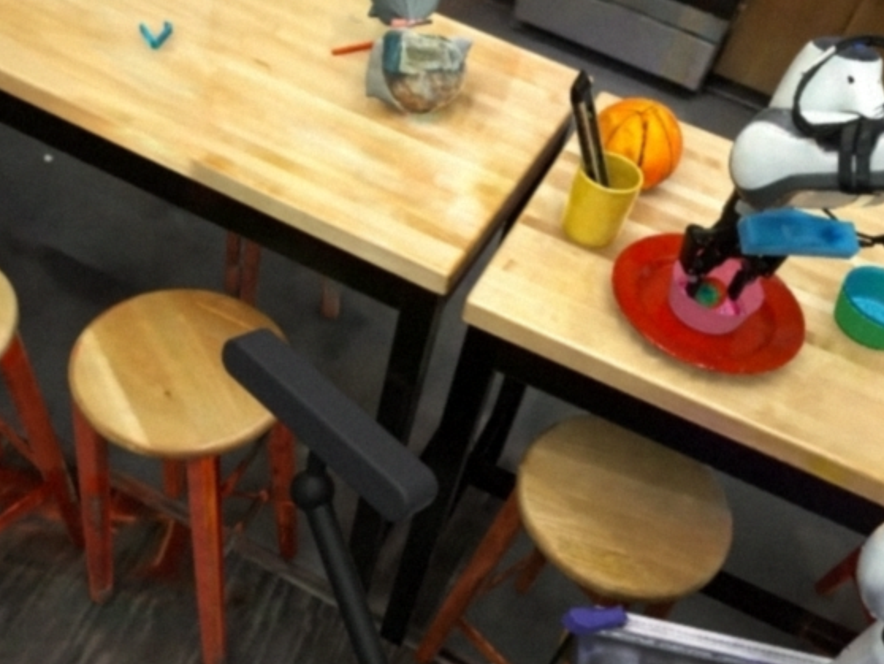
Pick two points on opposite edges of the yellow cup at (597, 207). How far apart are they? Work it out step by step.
Real span ≈ 12.9 cm
Edge pixels: (584, 245), (617, 153)
Span in the image = sqrt((617 - 584)^2 + (245 - 153)^2) = 98 px
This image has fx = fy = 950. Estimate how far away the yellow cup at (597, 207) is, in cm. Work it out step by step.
Depth = focal length * real span / span in the image = 950 * 12.9 / 98 = 125.1 cm
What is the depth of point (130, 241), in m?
2.524
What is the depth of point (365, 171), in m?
1.331
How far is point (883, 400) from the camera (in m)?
1.208
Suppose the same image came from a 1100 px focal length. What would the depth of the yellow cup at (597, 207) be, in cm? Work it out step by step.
Depth = focal length * real span / span in the image = 1100 * 12.9 / 98 = 144.8 cm
